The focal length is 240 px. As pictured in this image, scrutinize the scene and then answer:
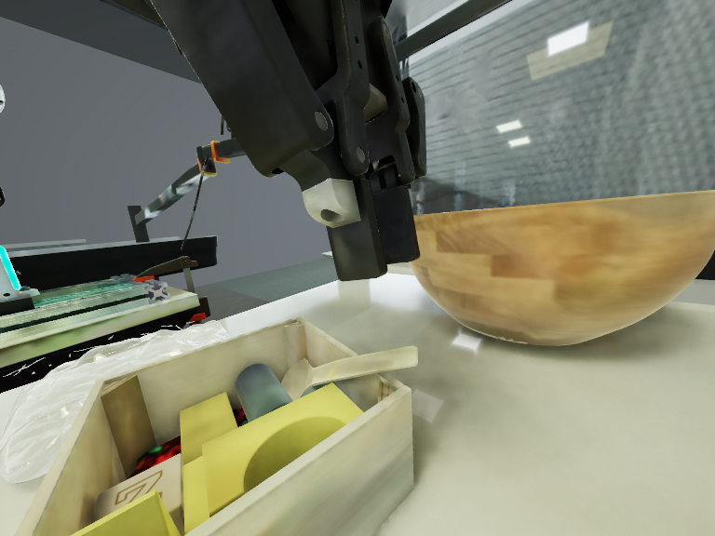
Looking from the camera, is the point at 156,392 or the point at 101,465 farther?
the point at 156,392

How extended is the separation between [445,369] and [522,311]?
88 millimetres

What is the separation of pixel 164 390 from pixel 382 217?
0.603 feet

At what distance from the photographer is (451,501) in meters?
0.12

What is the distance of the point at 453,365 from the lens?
233 millimetres

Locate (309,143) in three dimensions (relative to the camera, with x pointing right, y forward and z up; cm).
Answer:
(-1.3, 6.6, 3.5)

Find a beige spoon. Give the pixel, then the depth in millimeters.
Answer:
[370, 362], 130 millimeters

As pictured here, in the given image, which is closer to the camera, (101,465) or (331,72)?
(331,72)

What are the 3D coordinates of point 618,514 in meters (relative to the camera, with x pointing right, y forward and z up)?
(0.124, 0.113, -0.117)

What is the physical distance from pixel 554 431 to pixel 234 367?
0.755 ft

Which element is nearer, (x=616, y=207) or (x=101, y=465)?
(x=101, y=465)

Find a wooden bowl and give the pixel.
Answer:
[670,241]

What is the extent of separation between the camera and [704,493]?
0.388 feet

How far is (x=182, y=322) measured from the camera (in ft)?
1.73

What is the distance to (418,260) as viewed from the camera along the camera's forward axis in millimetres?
279

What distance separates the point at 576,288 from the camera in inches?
7.28

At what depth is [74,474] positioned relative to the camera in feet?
0.31

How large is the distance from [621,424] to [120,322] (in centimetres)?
67.7

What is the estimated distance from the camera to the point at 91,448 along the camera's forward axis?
0.367 feet
